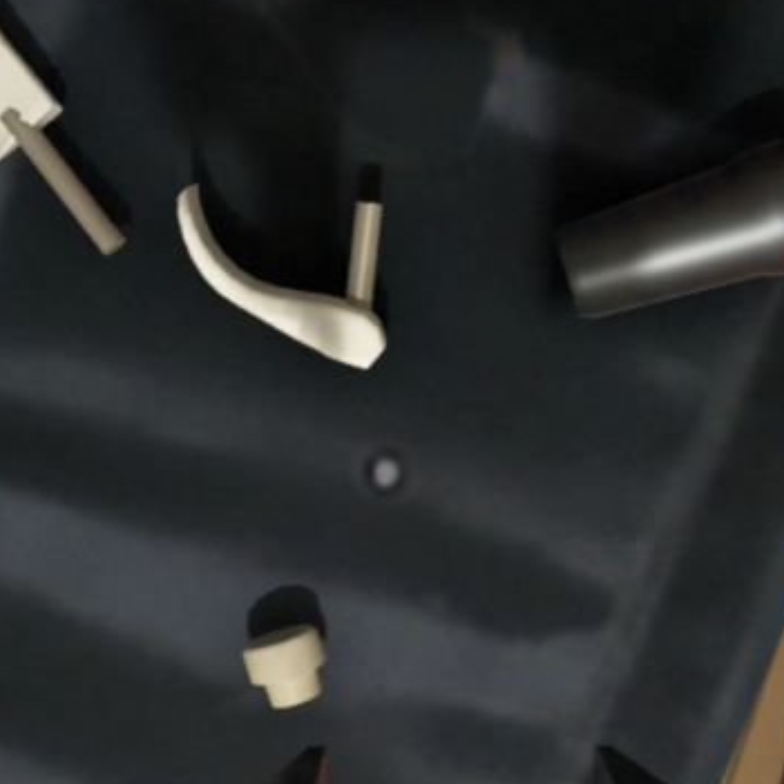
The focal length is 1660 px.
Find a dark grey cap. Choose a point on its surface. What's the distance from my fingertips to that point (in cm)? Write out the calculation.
Where the fingertips would meet: pixel (458, 762), depth: about 18.1 cm
Dark grey cap: pixel (626, 260), depth: about 23.7 cm
Forward = object depth - fingertip depth = 23.7 - 18.1 = 5.6 cm
Right of the fingertips: about 2.5 cm
Down from the fingertips: about -6.3 cm
Total distance = sqrt(forward^2 + right^2 + down^2) = sqrt(5.6^2 + 2.5^2 + (-6.3)^2) = 8.8 cm
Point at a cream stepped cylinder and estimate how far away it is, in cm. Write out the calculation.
Pixel: (298, 646)
Opposite edges: (250, 679), (323, 654)
Apparent size = sqrt((323 - 250)^2 + (679 - 654)^2) = 77 px
Real size: about 1.2 cm
Distance from the camera = focal length * real size / apparent size = 1660 * 1.2 / 77 = 25.9 cm
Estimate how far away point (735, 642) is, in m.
0.261
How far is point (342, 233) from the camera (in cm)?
25.1
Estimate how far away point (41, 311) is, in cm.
25.2
